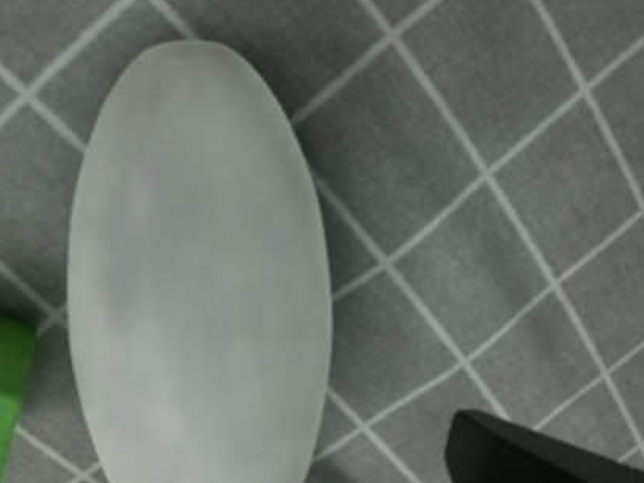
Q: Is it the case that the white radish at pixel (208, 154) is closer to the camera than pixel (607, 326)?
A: yes
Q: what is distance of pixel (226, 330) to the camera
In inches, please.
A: 5.3 inches
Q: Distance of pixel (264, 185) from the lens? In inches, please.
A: 5.2 inches
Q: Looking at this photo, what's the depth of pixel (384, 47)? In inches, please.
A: 6.8 inches
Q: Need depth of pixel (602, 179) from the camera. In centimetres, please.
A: 20.6 centimetres
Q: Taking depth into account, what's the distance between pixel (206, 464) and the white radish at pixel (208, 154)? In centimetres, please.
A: 6.4 centimetres
